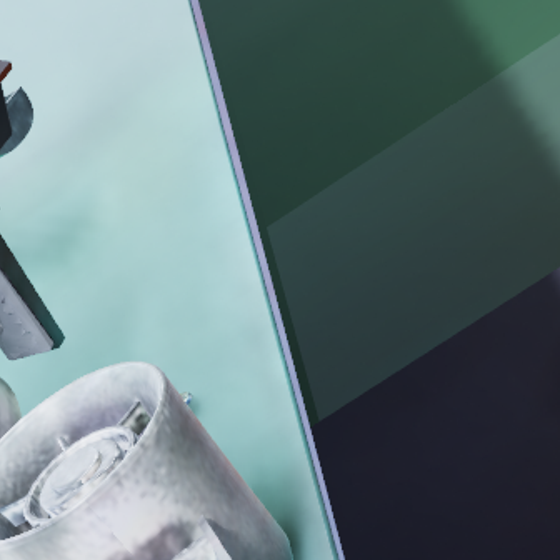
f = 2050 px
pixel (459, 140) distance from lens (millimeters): 2461
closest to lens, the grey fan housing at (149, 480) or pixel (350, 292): grey fan housing at (149, 480)
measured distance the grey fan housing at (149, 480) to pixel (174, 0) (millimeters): 440
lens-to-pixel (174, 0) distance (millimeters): 821
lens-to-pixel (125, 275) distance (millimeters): 625
